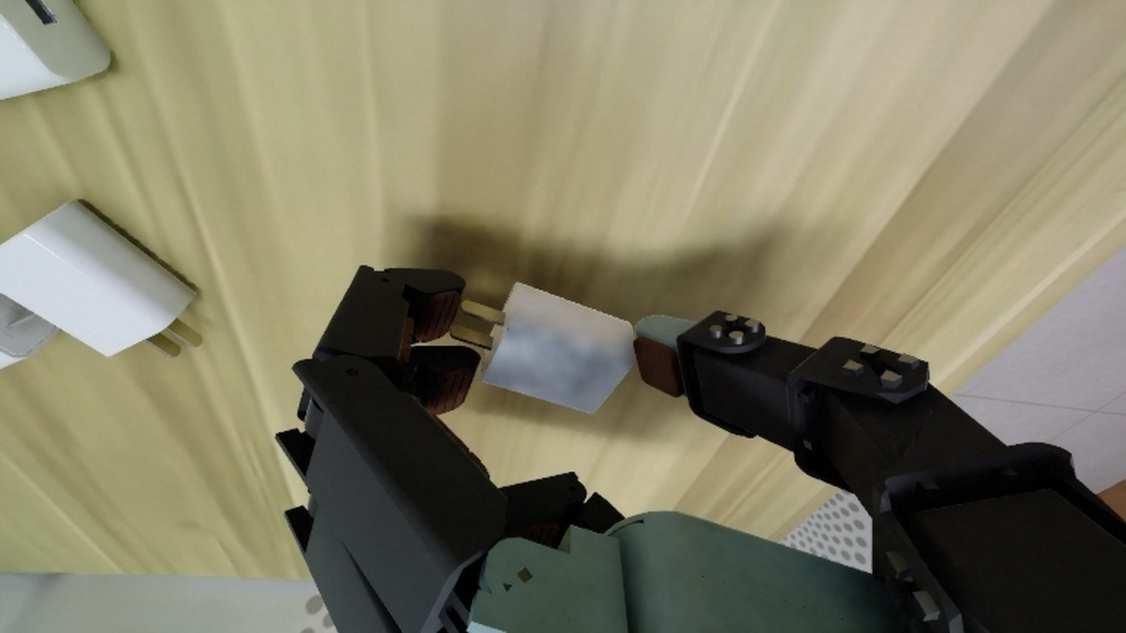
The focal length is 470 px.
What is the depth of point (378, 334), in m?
0.110
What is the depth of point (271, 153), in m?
0.152
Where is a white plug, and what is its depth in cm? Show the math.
Pixel: (537, 350)
Edge pixels: (524, 393), (559, 297)
Span in pixels = √((559 - 524)² + (393 - 297)²) = 102 px
True span ≈ 3.7 cm
Depth = focal length × true span / span in pixels = 470 × 3.7 / 102 = 17.0 cm
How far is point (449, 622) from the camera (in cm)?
7.3
